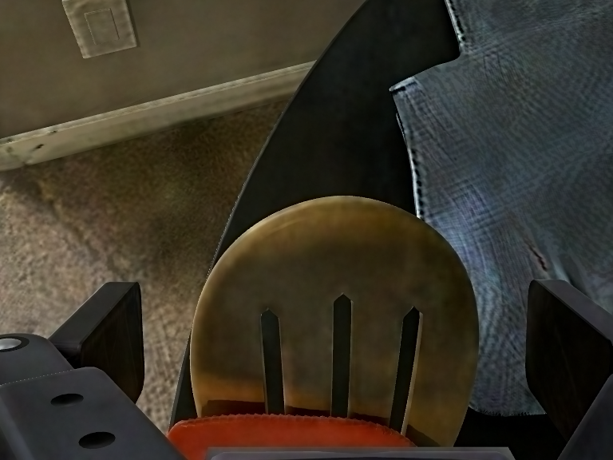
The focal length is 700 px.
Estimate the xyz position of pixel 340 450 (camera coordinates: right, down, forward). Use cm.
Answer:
(0.4, 2.3, 7.3)

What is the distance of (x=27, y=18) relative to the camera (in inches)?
34.68

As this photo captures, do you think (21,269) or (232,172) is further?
(232,172)

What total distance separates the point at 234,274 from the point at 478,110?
0.281m

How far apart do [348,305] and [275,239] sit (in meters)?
0.240

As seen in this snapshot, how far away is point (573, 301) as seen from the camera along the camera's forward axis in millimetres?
117

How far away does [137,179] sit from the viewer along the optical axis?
1189 millimetres

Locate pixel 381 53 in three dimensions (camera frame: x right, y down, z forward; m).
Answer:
(0.045, -0.104, 0.415)

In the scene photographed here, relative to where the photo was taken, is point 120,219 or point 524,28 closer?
point 524,28

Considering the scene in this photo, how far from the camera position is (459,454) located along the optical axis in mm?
70

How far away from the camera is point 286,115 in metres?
0.397

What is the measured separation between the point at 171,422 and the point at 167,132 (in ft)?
3.089

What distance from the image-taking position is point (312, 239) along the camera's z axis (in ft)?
0.410

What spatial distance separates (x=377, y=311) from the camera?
130 millimetres

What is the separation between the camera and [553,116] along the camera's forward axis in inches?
15.28

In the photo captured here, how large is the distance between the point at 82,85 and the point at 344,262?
3.292 ft

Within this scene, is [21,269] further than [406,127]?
Yes

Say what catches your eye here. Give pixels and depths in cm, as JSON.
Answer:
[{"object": "light wooden slotted spoon", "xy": [362, 261], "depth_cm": 12.6}]
